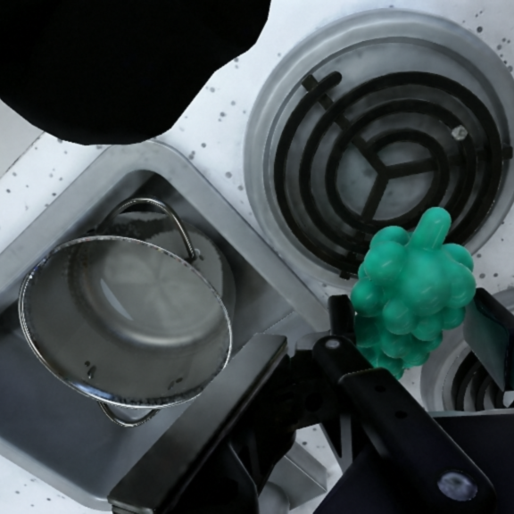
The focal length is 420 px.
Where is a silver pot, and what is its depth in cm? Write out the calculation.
Position in the image: (86, 353)
Opposite edges: (64, 382), (208, 238)
Span in pixels = sqrt((208 - 64)**2 + (382 - 238)**2) = 204 px
Real span ~ 13.5 cm
Distance from the camera = focal length * real span / span in pixels = 420 * 13.5 / 204 = 27.8 cm
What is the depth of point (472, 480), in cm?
6.6
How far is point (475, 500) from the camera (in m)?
0.063
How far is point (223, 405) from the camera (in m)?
0.089
